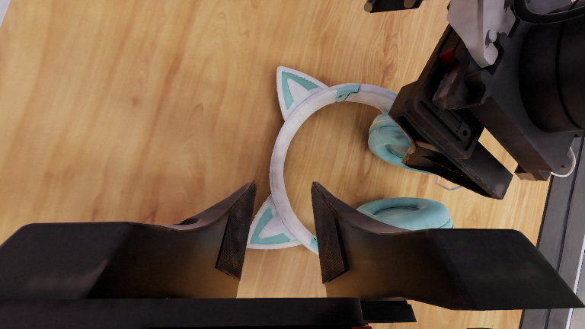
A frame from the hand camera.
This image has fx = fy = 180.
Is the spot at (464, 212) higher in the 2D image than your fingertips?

No.

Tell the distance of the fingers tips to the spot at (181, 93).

5.1 in in a straight line.

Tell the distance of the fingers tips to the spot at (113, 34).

7.7 in in a straight line.

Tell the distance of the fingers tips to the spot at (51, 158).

7.6 in in a straight line.

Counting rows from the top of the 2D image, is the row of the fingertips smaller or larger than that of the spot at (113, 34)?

The row number is larger for the fingertips.

